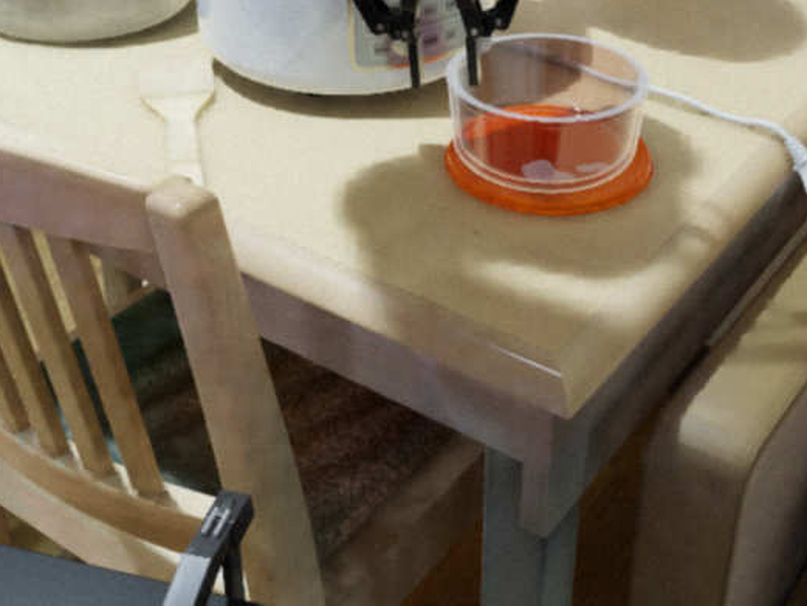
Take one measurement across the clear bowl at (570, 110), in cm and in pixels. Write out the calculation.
Actual size ≈ 13.9 cm
Opposite edges: (451, 113), (642, 113)
Apparent size = 642 - 451 = 191 px
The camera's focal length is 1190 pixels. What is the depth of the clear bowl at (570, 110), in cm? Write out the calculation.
Depth = focal length × actual size / apparent size = 1190 × 13.9 / 191 = 86.6 cm
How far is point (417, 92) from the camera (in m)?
1.01
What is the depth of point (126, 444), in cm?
85.8
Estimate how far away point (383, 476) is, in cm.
105.0
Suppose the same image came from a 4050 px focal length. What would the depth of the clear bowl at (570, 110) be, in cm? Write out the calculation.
Depth = focal length × actual size / apparent size = 4050 × 13.9 / 191 = 294.7 cm
